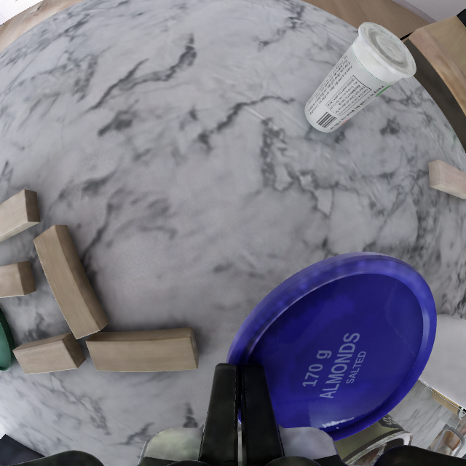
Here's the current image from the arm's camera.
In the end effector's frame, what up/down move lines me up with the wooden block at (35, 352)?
It's 4.8 cm down in the gripper's frame.
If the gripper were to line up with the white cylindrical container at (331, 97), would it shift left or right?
That's right.
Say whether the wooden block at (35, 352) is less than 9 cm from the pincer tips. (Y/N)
N.
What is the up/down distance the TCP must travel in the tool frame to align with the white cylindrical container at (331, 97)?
Estimate: 12.8 cm up.
